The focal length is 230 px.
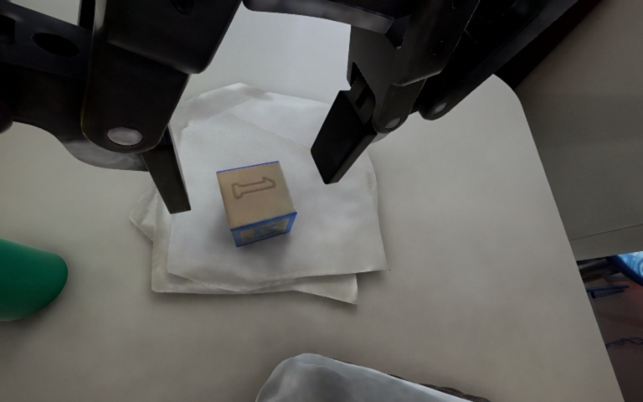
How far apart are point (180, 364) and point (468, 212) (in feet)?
0.66

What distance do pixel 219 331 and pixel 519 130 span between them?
0.31m

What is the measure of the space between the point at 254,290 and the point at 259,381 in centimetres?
3.9

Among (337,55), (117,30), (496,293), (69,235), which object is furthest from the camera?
(337,55)

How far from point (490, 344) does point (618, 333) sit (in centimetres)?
159.4

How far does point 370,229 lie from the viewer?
0.480 ft

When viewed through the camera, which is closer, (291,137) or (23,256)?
(23,256)

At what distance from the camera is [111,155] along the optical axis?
5.5 cm

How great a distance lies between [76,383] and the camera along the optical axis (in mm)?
92

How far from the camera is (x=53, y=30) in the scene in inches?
1.61

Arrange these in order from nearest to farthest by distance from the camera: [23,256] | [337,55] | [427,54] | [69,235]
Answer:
[427,54]
[23,256]
[69,235]
[337,55]

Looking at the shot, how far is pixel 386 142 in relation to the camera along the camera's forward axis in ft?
0.62

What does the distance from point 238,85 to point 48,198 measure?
125 millimetres

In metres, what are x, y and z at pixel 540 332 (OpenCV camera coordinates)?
(0.141, 0.085, 0.150)

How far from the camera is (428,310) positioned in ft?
0.46

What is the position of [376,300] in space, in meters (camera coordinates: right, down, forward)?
(0.031, 0.057, 0.134)

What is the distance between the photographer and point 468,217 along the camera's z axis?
0.578 ft

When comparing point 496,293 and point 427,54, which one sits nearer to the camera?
point 427,54

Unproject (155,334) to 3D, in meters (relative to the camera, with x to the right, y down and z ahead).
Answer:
(-0.074, 0.060, 0.104)

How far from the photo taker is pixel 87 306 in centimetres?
10.3

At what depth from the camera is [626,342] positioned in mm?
1029

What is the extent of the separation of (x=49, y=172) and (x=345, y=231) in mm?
160
